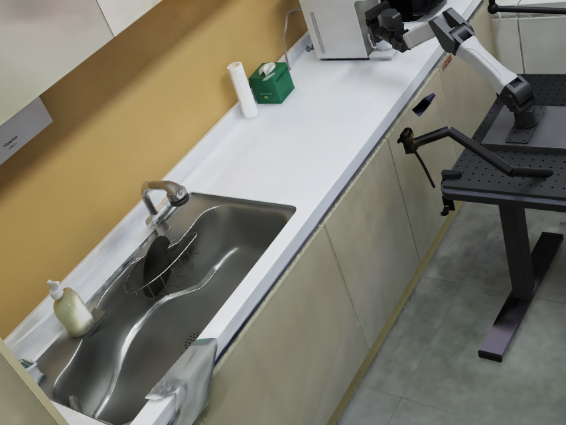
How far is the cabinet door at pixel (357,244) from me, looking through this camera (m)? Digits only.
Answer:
2.41
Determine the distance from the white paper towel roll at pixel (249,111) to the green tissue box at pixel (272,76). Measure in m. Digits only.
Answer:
0.16
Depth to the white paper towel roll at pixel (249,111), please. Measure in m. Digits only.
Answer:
2.70
